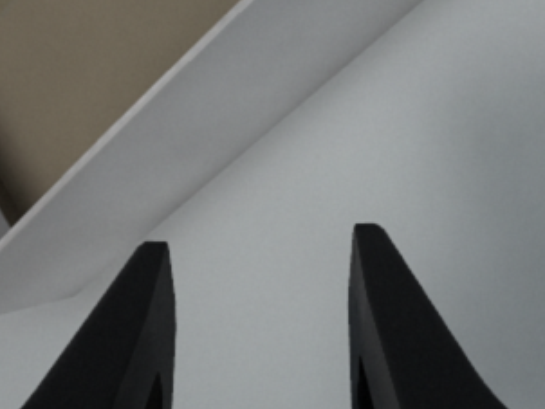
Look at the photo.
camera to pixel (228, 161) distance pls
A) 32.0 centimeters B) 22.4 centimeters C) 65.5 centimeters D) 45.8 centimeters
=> B) 22.4 centimeters
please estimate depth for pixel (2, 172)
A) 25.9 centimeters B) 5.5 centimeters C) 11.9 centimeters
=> A) 25.9 centimeters
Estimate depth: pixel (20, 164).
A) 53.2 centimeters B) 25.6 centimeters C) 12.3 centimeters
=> B) 25.6 centimeters
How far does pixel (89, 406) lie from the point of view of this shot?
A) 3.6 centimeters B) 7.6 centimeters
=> B) 7.6 centimeters
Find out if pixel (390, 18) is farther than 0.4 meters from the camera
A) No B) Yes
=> A) No
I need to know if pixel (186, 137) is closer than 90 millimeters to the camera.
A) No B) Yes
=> A) No
